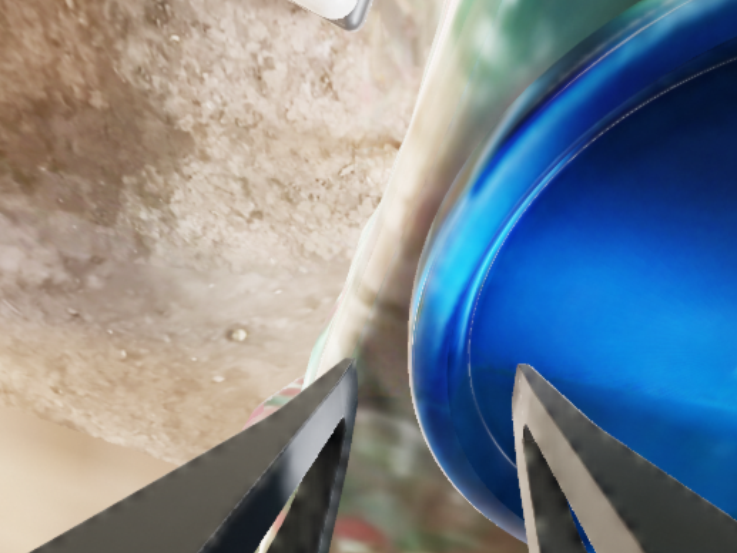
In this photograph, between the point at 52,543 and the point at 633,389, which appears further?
the point at 633,389

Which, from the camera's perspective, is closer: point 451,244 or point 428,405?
point 451,244

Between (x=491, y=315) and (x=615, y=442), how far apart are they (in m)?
0.05

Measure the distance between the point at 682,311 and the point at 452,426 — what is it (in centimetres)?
6.8

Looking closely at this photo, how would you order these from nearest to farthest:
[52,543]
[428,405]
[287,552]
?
1. [52,543]
2. [287,552]
3. [428,405]

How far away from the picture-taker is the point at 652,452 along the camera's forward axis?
0.398 feet

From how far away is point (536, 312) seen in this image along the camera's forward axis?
0.346 feet

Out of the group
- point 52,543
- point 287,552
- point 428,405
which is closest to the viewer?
point 52,543

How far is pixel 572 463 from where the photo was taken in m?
0.06

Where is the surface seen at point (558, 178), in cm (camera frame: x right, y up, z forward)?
(4.3, 2.2, 8.8)

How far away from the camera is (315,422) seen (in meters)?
0.08

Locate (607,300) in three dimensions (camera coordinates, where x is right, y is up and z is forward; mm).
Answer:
(62, -6, 100)

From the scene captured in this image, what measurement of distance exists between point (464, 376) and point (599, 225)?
0.06 metres

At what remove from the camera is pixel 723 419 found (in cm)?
11.1

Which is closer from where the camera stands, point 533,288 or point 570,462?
point 570,462

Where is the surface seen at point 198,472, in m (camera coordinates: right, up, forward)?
(-0.022, -0.026, 0.061)

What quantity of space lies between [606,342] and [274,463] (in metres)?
0.09

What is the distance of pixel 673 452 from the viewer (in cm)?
12.0

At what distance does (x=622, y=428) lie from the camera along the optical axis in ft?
0.39

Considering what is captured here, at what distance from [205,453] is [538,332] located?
82 mm

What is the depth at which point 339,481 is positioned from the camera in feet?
0.32

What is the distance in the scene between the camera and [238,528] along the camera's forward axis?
54mm

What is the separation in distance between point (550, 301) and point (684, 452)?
7.3 centimetres
